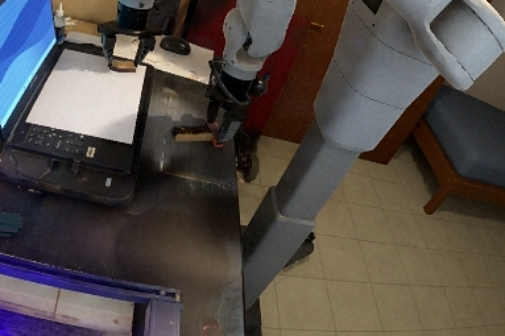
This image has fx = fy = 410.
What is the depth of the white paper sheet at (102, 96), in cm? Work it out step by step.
Physical size ≈ 20.8 cm
Opposite edges: (44, 85), (138, 104)
Apparent size = √((138 − 44)² + (104 − 85)²) = 96 px
Distance = focal length × physical size ÷ apparent size = 410 × 20.8 ÷ 96 = 88.8 cm
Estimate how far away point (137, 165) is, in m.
0.757
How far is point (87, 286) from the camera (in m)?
0.486
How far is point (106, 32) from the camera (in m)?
0.853
